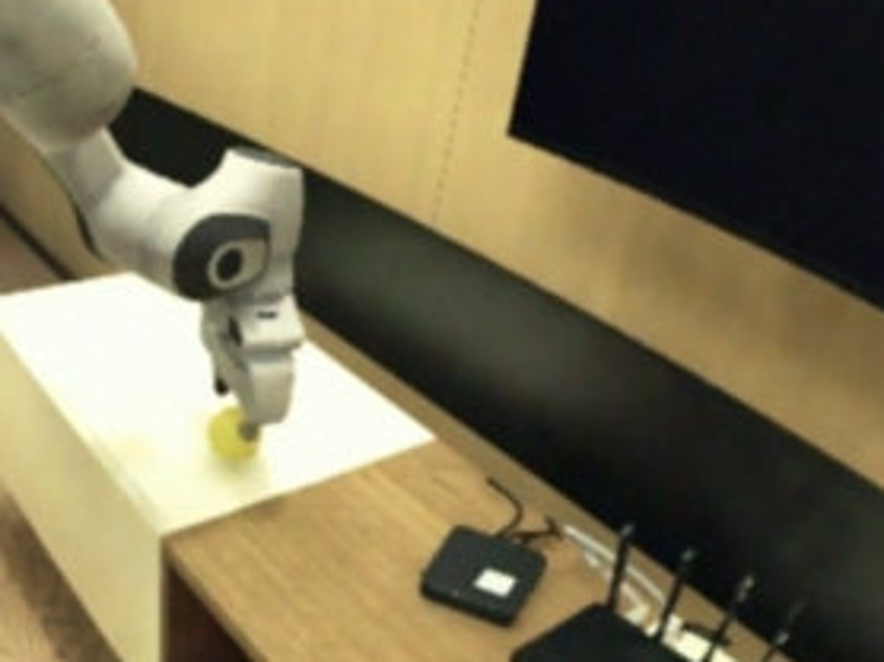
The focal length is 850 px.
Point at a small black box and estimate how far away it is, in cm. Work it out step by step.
Pixel: (481, 568)
Edge pixels: (432, 557), (530, 594)
Apparent size = sqrt((530 - 432)**2 + (594 - 557)**2) = 105 px
Physical size ~ 10.5 cm
Distance = focal length * physical size / apparent size = 850 * 10.5 / 105 = 85.0 cm
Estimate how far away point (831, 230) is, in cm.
61.3
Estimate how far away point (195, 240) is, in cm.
70.9
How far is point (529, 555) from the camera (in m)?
0.863
